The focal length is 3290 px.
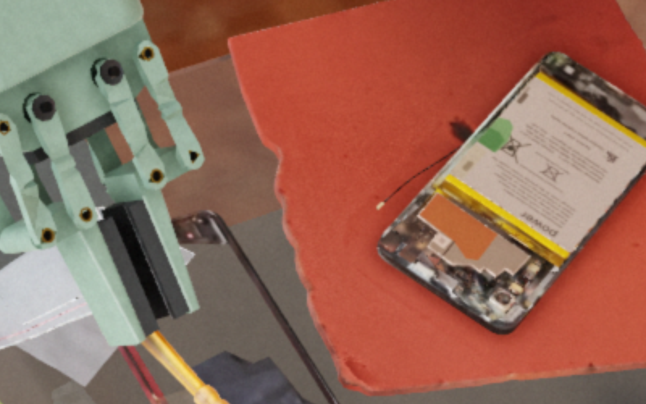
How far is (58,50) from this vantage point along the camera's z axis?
1.28 m

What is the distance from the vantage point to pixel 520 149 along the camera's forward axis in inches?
59.49

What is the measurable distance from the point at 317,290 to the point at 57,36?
0.714 feet

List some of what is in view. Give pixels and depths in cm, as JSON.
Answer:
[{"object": "red work mat", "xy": [333, 141], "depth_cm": 149.9}, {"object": "orange screwdriver", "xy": [189, 378], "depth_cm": 131.6}]

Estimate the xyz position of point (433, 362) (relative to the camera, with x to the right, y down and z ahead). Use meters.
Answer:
(0.048, 0.070, 1.434)

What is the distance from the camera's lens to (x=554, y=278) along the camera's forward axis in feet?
4.83

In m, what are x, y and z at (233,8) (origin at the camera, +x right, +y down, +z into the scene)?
(-0.080, -0.172, 2.932)

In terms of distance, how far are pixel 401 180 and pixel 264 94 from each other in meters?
0.07

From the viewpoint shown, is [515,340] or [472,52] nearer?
[515,340]

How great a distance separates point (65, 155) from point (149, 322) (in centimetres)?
7.6

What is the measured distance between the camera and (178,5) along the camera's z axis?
292.0cm

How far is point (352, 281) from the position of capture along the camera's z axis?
145.1 cm

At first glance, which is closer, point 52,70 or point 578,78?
point 52,70

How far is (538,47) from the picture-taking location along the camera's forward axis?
5.124 ft

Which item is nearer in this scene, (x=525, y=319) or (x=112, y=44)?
(x=112, y=44)

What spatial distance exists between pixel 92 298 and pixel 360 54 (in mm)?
271

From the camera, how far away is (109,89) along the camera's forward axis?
1.30 meters

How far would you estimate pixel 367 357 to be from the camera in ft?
4.68
